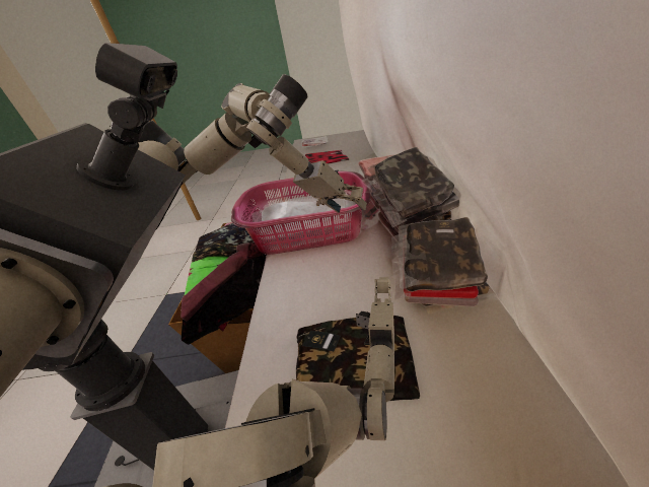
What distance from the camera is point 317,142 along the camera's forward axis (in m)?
2.343

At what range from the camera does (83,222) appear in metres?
0.386

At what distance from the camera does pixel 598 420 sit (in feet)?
1.420

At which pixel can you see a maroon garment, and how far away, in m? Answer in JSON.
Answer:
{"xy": [205, 292], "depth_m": 0.960}

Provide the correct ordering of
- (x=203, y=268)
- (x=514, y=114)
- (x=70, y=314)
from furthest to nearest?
(x=203, y=268)
(x=70, y=314)
(x=514, y=114)

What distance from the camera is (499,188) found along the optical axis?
1.481ft

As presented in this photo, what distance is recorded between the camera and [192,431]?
904 mm

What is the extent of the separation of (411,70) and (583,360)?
24.18 inches

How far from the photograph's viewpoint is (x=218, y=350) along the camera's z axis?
1281 mm

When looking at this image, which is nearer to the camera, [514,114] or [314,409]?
[314,409]

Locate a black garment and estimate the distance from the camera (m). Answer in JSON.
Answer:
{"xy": [231, 293], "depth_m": 0.980}

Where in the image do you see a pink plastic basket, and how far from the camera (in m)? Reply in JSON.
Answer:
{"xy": [246, 208], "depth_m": 1.225}

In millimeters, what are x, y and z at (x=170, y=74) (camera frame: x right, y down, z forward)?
(-229, -256, 455)

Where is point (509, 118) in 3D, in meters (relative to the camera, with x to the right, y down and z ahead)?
(0.235, -0.157, 0.342)

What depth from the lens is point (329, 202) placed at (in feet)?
2.477

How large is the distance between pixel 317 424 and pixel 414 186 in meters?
0.887

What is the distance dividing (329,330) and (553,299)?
50.4 cm

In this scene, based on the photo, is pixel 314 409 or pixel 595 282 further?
pixel 595 282

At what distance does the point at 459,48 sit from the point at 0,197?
0.587 m

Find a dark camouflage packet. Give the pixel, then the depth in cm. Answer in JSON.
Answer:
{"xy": [428, 251], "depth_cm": 79.6}

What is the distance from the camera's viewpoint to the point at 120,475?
3.101ft
